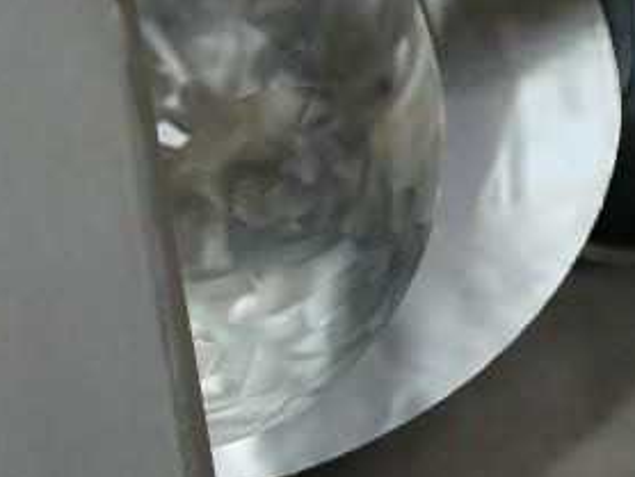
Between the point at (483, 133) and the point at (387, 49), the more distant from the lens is the point at (387, 49).
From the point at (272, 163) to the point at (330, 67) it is 4.8 cm.
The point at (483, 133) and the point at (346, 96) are 14.0 cm apart.
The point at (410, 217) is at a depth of 60.3 cm.
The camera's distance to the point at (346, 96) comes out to 63.1 cm.
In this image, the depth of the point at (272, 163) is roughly 64.6 cm.
